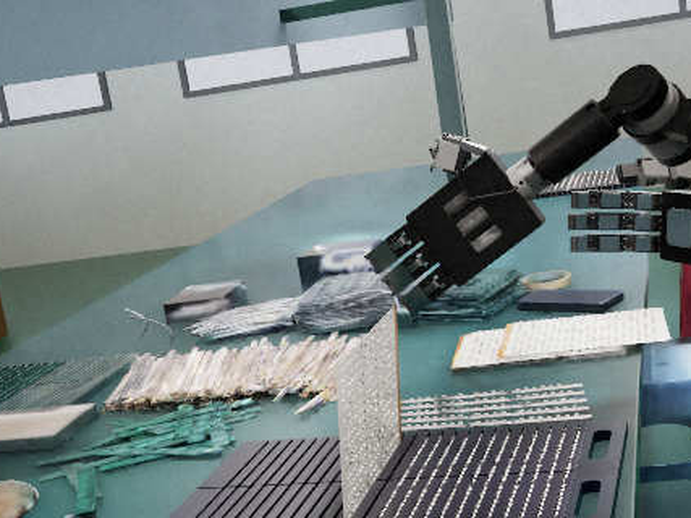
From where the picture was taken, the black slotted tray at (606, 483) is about 4 ft away.
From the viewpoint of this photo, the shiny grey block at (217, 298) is 7 ft away.
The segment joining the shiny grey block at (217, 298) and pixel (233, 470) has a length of 3 ft.
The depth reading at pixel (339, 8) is 7 ft.
